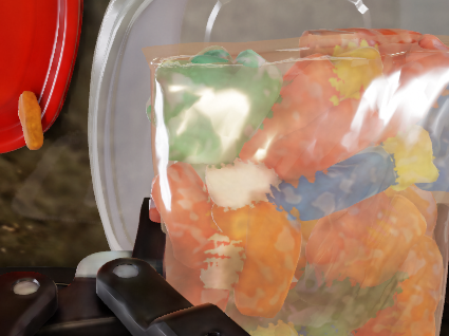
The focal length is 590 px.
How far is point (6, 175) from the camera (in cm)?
33.0
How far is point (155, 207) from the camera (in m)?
0.141
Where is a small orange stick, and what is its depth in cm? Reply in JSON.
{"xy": [29, 116], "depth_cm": 28.6}
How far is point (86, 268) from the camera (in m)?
0.126
